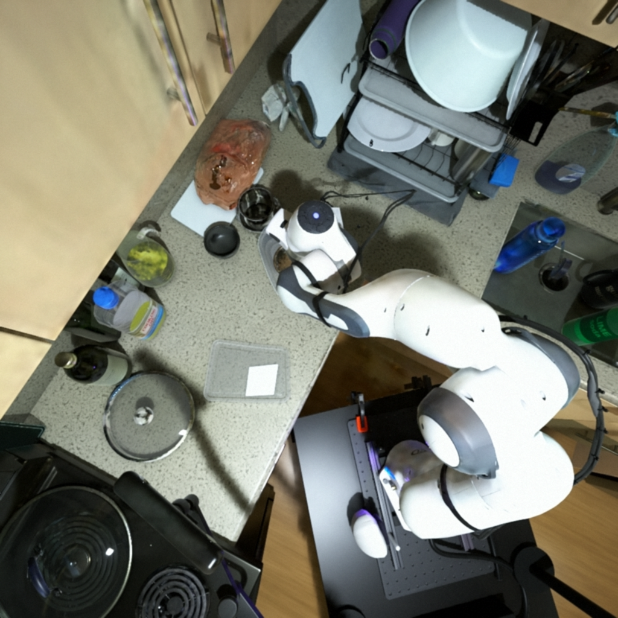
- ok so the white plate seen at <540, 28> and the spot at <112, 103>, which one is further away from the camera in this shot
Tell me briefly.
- The more distant is the white plate seen at <540, 28>.
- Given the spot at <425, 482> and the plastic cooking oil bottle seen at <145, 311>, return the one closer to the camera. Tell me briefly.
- Should be the spot at <425, 482>.
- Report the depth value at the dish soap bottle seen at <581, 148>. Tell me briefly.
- It's about 1049 mm away.
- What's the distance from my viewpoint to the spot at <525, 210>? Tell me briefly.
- I'd say 1264 mm.
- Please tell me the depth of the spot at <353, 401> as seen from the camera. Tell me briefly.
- It's roughly 1167 mm from the lens.
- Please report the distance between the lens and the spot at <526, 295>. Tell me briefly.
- Somewhere near 1304 mm.
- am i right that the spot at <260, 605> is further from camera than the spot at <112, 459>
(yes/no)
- yes
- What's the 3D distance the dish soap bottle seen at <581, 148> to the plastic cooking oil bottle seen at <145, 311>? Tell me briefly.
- That's roughly 1230 mm.
